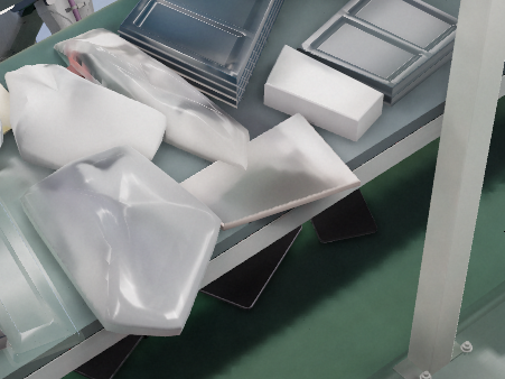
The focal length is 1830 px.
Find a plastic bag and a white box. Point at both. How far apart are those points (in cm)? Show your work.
Plastic bag: at (172, 98), depth ≈ 201.2 cm
White box: at (348, 112), depth ≈ 198.8 cm
Gap in the image plane ≈ 19.2 cm
Depth gap = 201.2 − 198.8 = 2.4 cm
Distance = √(gap in the image plane² + depth gap²) = √(19.2² + 2.4²) = 19.3 cm
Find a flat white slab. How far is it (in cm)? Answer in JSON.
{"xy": [298, 167], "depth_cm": 196.5}
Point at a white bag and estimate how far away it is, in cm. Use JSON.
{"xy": [158, 243], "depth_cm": 184.6}
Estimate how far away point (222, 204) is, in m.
1.927
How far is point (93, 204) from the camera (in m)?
1.855
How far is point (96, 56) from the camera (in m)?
2.029
